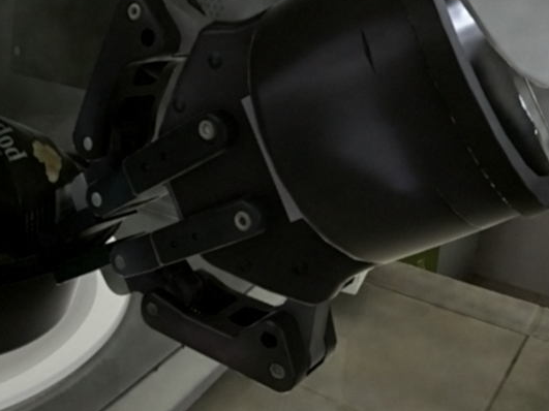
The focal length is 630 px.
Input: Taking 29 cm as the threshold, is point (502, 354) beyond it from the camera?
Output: yes
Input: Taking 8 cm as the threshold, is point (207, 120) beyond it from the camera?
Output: yes
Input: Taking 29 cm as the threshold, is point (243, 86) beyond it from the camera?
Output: no
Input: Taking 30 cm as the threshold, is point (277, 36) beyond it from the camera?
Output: no
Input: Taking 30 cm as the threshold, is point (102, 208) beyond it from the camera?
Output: no
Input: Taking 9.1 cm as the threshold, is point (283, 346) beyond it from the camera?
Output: yes
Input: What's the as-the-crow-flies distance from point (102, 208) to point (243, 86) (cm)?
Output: 6.8
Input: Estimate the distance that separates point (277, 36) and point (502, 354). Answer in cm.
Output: 33.7
